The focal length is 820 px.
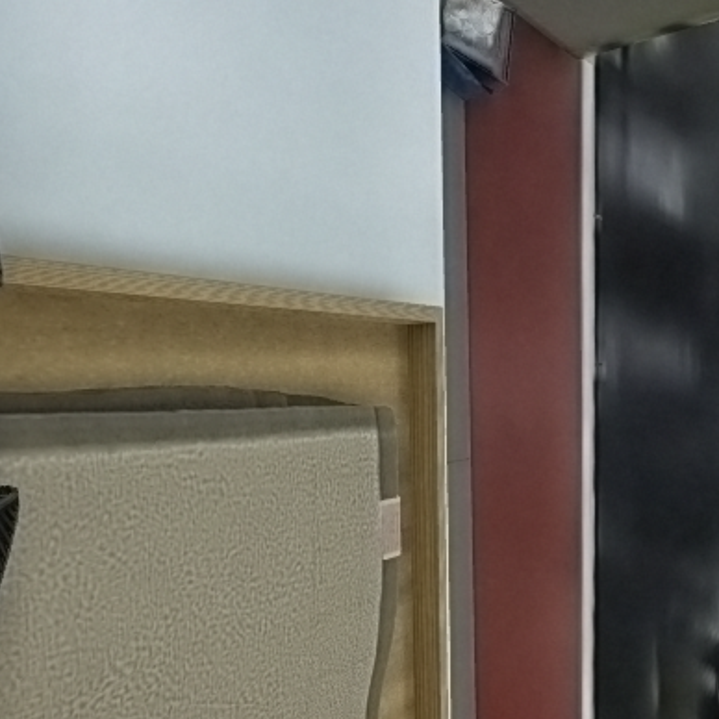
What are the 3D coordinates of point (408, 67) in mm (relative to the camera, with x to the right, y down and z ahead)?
(25, -151, 466)

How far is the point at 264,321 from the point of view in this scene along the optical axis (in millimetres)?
350

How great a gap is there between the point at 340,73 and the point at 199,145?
0.108 metres

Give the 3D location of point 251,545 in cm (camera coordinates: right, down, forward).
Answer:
(-4.1, 7.0, 29.8)

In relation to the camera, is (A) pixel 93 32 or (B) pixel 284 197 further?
(B) pixel 284 197

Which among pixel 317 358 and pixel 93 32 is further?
pixel 317 358

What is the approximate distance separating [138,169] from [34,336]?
0.270ft

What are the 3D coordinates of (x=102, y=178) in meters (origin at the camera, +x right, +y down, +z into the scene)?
(-0.091, -0.062, 0.298)

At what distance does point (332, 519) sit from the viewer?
0.339m

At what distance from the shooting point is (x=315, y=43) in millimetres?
401

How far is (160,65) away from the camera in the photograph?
0.323 meters

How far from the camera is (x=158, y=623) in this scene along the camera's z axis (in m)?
0.262

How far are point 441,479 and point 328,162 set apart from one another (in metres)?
0.168

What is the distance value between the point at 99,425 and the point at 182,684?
9.7 cm

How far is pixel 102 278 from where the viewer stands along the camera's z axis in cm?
26.4

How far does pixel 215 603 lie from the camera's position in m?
0.283

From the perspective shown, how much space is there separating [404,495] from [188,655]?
18.4 centimetres

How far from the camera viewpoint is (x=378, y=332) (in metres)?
0.419

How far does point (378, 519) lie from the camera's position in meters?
0.369

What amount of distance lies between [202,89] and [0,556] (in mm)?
225
